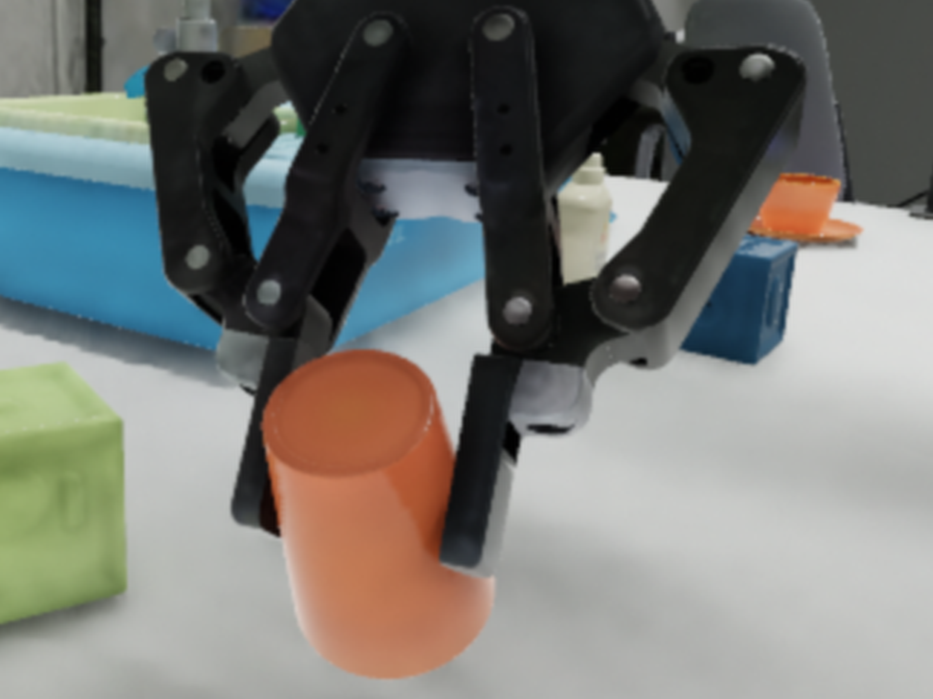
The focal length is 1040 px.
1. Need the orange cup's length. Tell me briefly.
Judging from the image, the orange cup is about 2.5 inches long.
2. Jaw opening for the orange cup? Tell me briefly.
The physical width of the orange cup comes out to 1.2 inches.
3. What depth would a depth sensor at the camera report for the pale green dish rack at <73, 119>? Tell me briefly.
Measured from the camera, the pale green dish rack at <73, 119> is 20.5 inches away.
